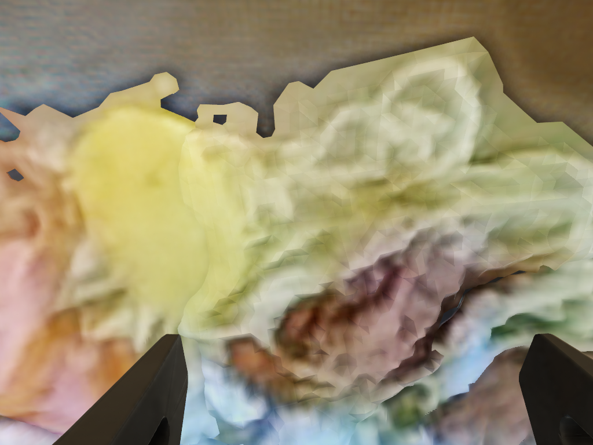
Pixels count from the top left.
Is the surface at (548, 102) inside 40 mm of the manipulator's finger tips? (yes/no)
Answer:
no
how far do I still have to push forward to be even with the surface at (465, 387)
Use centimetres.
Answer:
2 cm
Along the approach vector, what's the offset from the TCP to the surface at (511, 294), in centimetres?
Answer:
3 cm
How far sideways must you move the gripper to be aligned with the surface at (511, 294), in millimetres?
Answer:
right 48 mm
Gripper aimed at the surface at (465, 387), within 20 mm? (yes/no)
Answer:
no
